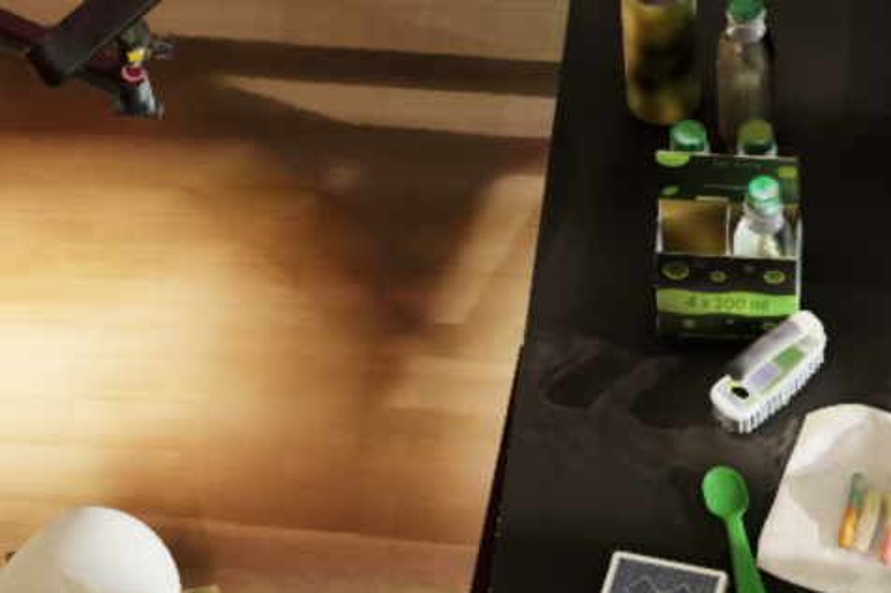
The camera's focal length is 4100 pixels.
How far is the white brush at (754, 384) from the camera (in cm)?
317.0
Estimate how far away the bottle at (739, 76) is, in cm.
326.6
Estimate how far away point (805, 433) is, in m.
3.162
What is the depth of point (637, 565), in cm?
309.5
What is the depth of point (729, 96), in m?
3.280
